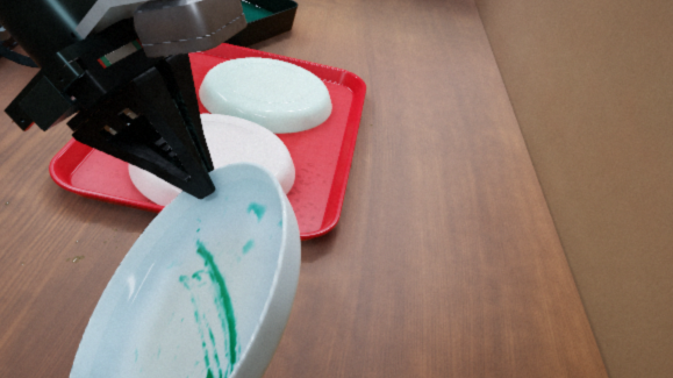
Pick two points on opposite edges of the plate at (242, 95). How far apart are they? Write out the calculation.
Physical size ≈ 17.5 cm
Edges: (207, 74), (330, 113)
Apparent size = √((330 − 207)² + (113 − 74)²) = 129 px
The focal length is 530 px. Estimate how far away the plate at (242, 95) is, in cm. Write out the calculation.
Distance from the camera = focal length × physical size / apparent size = 530 × 17.5 / 129 = 71.9 cm
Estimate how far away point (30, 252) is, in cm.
47.9
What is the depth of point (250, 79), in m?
0.733
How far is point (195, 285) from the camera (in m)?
0.317
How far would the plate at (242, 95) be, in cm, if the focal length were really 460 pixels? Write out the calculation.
Distance from the camera = focal length × physical size / apparent size = 460 × 17.5 / 129 = 62.4 cm
